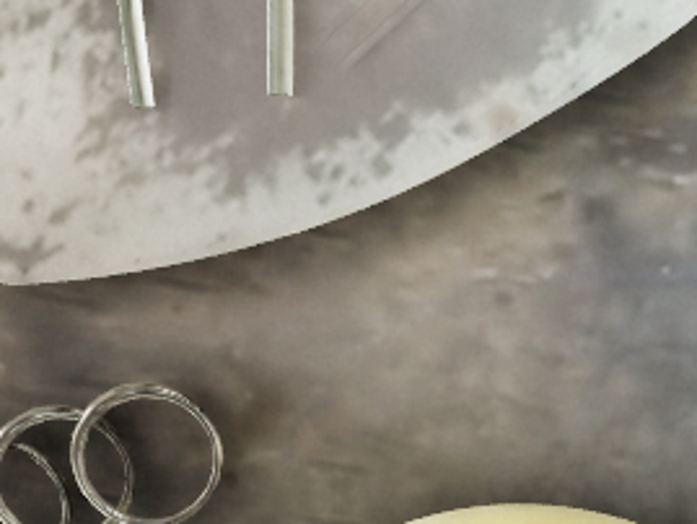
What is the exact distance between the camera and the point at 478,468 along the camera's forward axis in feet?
0.57

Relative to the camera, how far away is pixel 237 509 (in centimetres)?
17.9

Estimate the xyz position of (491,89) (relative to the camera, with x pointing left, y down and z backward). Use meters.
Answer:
(-0.019, -0.023, -0.155)

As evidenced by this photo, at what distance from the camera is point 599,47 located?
0.500 ft

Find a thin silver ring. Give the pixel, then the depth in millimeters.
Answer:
[107,509], 175 millimeters

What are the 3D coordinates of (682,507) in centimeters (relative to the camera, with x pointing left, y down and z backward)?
(-5.2, 3.8, -17.2)

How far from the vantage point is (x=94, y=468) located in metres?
0.18

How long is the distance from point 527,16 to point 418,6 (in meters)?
0.01

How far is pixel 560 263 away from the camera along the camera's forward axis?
6.60 inches

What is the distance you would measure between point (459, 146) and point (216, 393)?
0.178ft

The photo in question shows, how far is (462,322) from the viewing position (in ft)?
0.56

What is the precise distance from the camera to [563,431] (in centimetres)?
17.2

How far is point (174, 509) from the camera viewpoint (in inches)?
7.09

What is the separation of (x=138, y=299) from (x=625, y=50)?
0.08 metres

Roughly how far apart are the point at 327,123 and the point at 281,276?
2.7 centimetres
